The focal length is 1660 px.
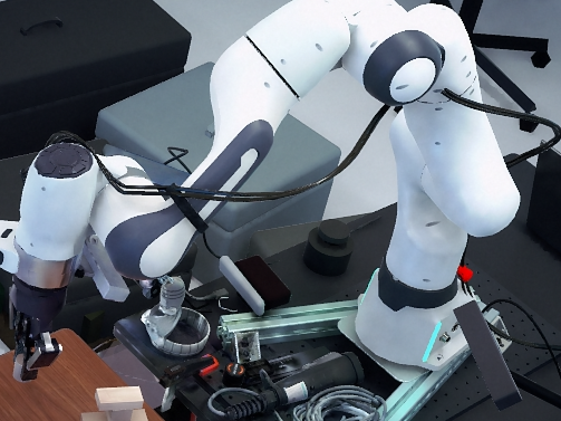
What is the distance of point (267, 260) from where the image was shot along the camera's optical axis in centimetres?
281.4

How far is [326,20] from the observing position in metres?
2.080

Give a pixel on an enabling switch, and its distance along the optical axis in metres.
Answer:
[269, 399], 2.494 metres

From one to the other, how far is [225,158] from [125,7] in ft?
6.874

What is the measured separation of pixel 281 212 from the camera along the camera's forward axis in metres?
3.852

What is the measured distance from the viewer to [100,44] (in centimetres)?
392.8

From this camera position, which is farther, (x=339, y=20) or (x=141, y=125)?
(x=141, y=125)

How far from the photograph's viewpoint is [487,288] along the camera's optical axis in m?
2.859

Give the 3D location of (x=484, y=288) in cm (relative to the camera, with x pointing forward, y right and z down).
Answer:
(285.7, 35.1, 13.4)

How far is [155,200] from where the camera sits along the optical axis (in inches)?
81.78

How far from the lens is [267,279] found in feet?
8.673

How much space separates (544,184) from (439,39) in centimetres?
80.6

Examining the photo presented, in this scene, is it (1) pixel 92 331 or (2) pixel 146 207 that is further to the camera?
(1) pixel 92 331

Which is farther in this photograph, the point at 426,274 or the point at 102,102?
the point at 102,102

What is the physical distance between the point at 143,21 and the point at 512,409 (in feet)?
5.724

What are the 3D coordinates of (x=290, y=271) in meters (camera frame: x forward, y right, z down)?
(2.803, 0.017, 0.103)

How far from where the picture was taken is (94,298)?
137.31 inches

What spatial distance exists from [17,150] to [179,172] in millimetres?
1517
